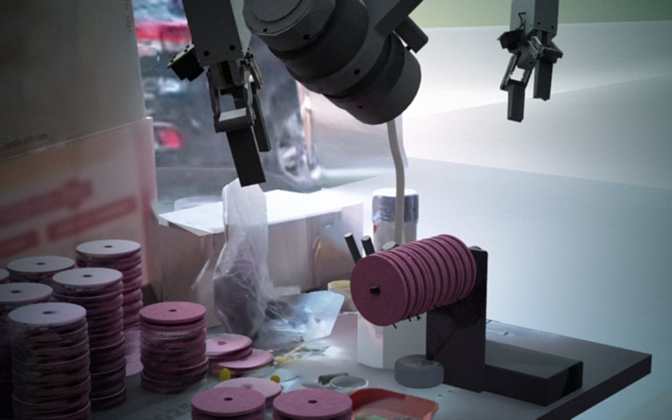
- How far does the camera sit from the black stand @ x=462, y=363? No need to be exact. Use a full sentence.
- The depth of the black stand @ x=462, y=363 is 162 cm.
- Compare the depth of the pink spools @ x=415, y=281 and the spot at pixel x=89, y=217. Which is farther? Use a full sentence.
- Given the pink spools @ x=415, y=281 and the spot at pixel x=89, y=217, the farther one from the lens is the spot at pixel x=89, y=217.
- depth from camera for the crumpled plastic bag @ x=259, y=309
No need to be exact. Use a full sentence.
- The crumpled plastic bag @ x=259, y=309 appears at a camera distance of 180 cm.
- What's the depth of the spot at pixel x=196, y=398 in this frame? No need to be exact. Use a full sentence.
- The spot at pixel x=196, y=398 appears at a camera distance of 146 cm.
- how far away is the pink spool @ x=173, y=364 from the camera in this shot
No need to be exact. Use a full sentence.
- The depth of the pink spool @ x=173, y=364 is 160 cm.
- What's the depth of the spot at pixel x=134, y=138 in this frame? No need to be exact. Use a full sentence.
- In this image, the depth of the spot at pixel x=134, y=138 is roughly 193 cm.
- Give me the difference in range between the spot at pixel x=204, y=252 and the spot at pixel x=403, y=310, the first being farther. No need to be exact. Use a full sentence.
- The depth of the spot at pixel x=204, y=252 exceeds that of the spot at pixel x=403, y=310 by 41 cm.
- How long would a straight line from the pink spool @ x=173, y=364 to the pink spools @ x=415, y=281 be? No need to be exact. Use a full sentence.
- A string stretched from the pink spool @ x=173, y=364 to the pink spools @ x=415, y=281 would measure 35 cm.
